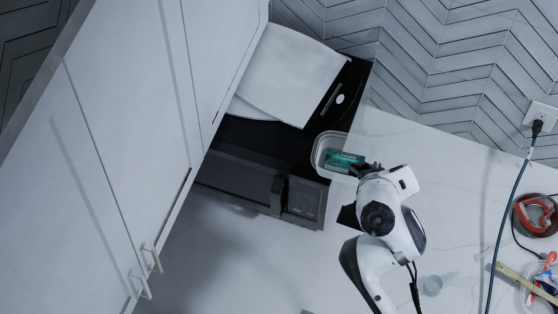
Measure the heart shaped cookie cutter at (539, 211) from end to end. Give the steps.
Actual span: about 10.1 cm
Edges: (521, 221), (553, 204)
Span in pixels = sqrt((553 - 521)^2 + (221 - 204)^2) = 36 px
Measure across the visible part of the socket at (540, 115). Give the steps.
Actual span: about 7.7 cm
Edges: (527, 111), (555, 121)
Span in pixels = sqrt((555 - 527)^2 + (121 - 111)^2) = 30 px
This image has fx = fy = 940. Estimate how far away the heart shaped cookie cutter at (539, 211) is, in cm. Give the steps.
Distance = focal length * actual span / span in pixels = 940 * 10.1 / 36 = 263.7 cm
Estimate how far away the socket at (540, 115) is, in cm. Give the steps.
Distance = focal length * actual span / span in pixels = 940 * 7.7 / 30 = 241.3 cm
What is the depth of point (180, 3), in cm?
167.0
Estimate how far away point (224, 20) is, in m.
2.003
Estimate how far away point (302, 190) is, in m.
2.327
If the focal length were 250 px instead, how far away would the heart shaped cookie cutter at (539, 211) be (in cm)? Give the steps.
Distance = focal length * actual span / span in pixels = 250 * 10.1 / 36 = 70.1 cm
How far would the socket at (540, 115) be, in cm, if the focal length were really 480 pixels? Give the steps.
Distance = focal length * actual span / span in pixels = 480 * 7.7 / 30 = 123.2 cm
